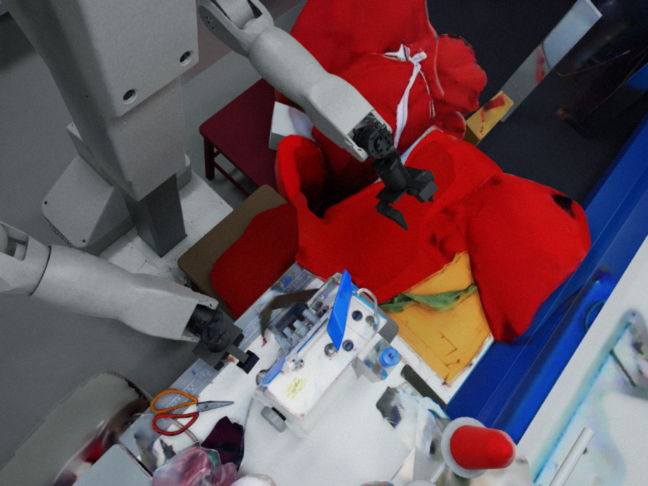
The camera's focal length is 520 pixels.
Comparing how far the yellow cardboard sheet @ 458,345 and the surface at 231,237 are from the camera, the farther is the surface at 231,237.
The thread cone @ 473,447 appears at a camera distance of 0.80 metres.
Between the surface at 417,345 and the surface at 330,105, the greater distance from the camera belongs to the surface at 417,345.
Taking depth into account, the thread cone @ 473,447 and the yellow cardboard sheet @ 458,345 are 0.60 metres apart.
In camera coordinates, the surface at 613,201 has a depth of 1.63 metres.
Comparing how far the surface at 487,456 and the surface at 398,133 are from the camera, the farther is the surface at 398,133.
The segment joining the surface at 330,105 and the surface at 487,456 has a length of 0.69 metres.
